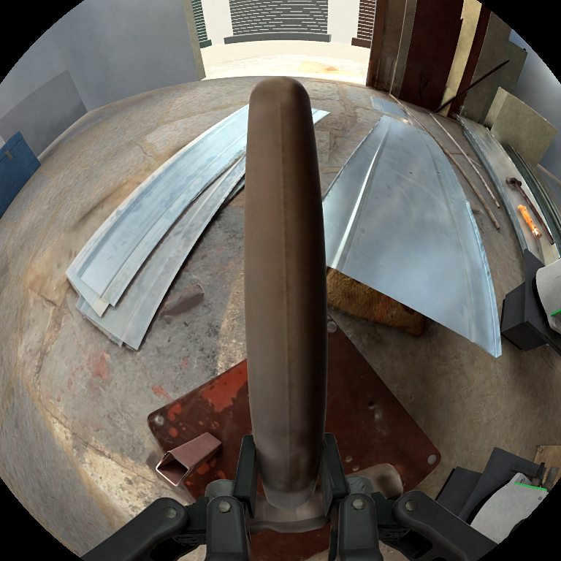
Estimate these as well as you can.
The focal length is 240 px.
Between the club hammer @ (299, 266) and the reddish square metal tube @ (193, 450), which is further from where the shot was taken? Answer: reddish square metal tube
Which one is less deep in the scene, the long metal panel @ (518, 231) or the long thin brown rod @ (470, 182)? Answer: long metal panel
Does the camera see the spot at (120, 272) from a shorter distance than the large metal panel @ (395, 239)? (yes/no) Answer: No.
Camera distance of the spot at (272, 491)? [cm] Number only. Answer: 8.0
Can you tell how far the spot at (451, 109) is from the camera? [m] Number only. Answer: 1.023
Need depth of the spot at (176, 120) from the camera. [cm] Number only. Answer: 103.9
